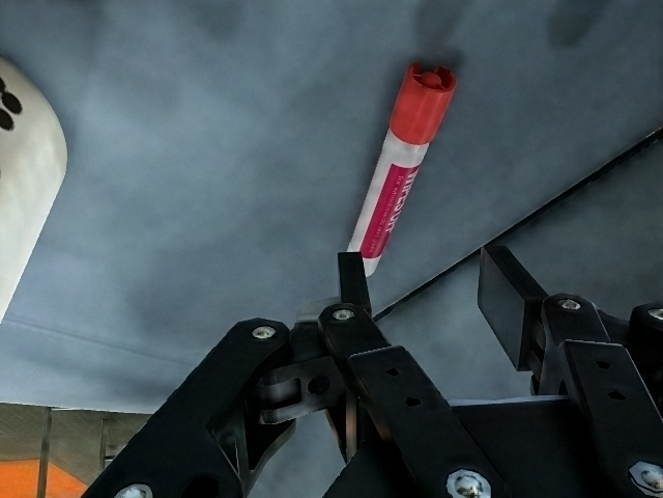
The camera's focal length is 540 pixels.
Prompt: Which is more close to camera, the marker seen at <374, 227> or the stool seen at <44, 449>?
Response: marker

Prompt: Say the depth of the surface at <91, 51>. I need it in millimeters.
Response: 188

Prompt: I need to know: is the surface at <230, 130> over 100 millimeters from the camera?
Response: Yes.

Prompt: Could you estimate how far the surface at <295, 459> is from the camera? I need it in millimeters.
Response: 364

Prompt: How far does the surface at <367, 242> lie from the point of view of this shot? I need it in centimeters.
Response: 25.4

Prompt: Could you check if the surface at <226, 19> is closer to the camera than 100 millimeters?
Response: No.

